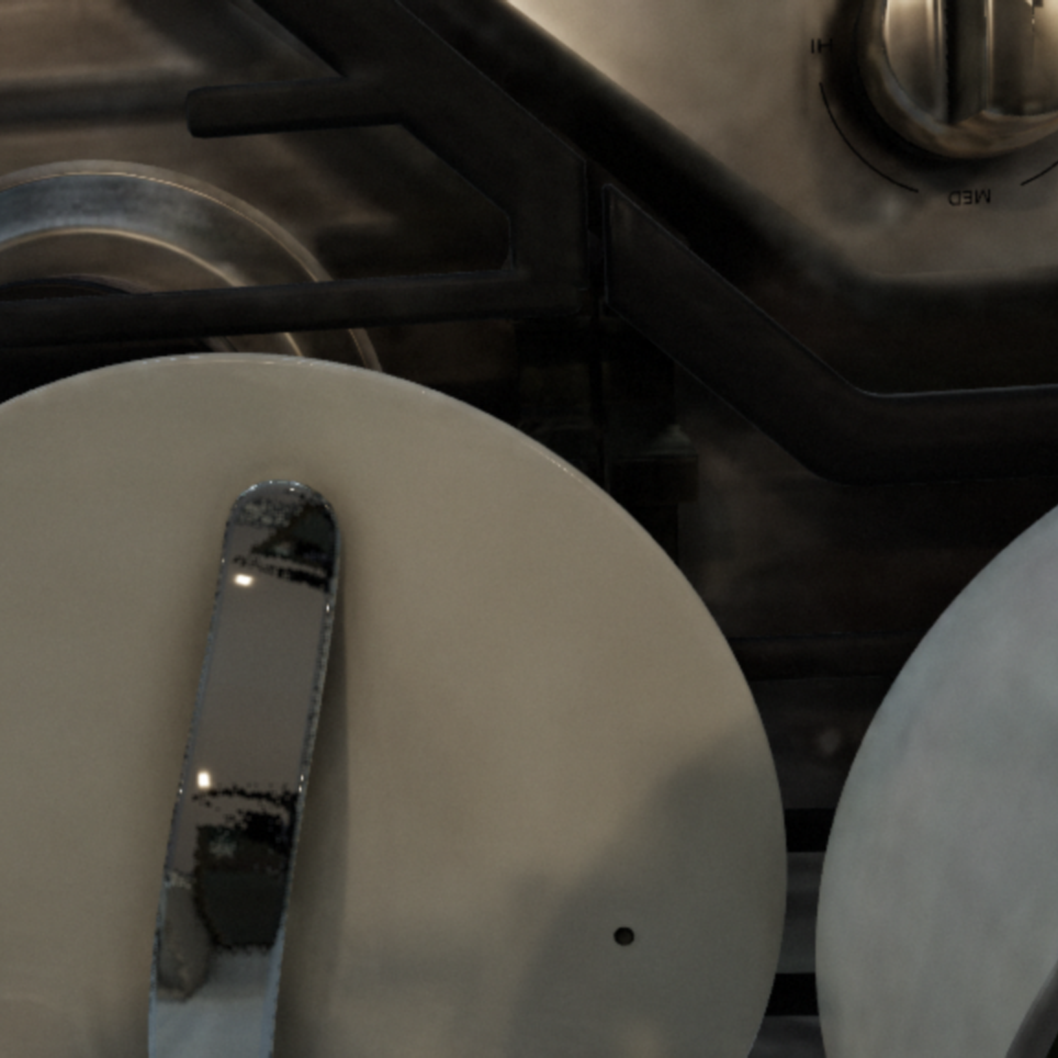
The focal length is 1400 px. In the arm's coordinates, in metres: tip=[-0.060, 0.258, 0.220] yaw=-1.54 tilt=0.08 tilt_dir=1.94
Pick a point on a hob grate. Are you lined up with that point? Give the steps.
Hob grate: at (471, 135)
Going straight down, the gripper lands at: (531, 506)
Gap right in the image ~ -0.011 m
Gap up in the image ~ 0.063 m
Image right, in the arm's axes = (cos(yaw), sin(yaw)) = (cos(-1.54), sin(-1.54)) = (0.031, -1.000)
Image up, in the arm's axes = (-sin(yaw), cos(yaw)) = (1.000, 0.031)
Move = gap right * image right + gap up * image up = -0.011 * (0.031, -1.000) + 0.063 * (1.000, 0.031) = (0.063, 0.013) m
Target = tip + move = (-0.060, 0.258) + (0.063, 0.013) = (0.003, 0.271) m
Length of the move = sqrt(0.063**2 + 0.013**2) = 0.064 m
Lined up (within 0.02 m)? 0.064 >= 0.02, so no
